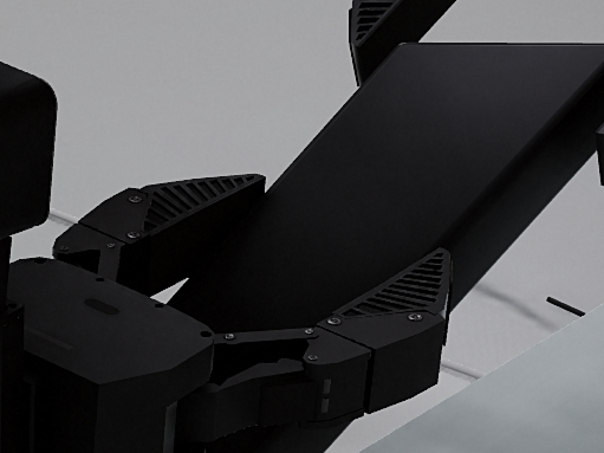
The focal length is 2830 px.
real distance pixel (424, 224) to pixel (181, 189):
8.8 cm
camera range to pixel (424, 224):
99.1 cm
pixel (329, 129) camera range:
103.4 cm
range to pixel (181, 189):
100.5 cm
pixel (197, 296) distance from viewpoint:
98.4 cm
pixel (341, 316) depth from viewpoint:
93.0 cm
distance from pixel (329, 129) to pixel (197, 296):
9.1 cm
